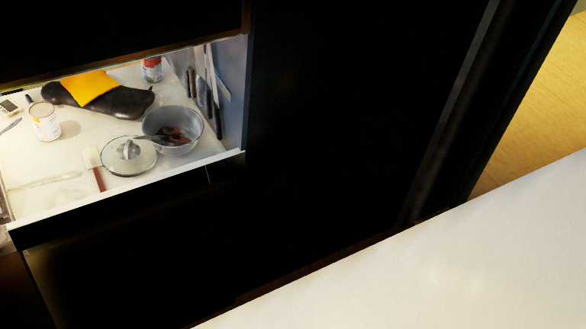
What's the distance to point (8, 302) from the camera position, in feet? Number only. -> 5.5
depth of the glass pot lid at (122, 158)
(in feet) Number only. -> 5.7
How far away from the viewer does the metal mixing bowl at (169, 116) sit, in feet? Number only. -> 6.1
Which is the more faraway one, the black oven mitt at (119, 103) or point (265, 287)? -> point (265, 287)
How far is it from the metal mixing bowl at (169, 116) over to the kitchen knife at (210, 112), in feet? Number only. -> 0.5
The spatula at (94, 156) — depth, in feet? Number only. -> 5.7
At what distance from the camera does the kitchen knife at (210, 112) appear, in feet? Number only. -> 6.0
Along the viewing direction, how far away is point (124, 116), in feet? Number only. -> 6.1
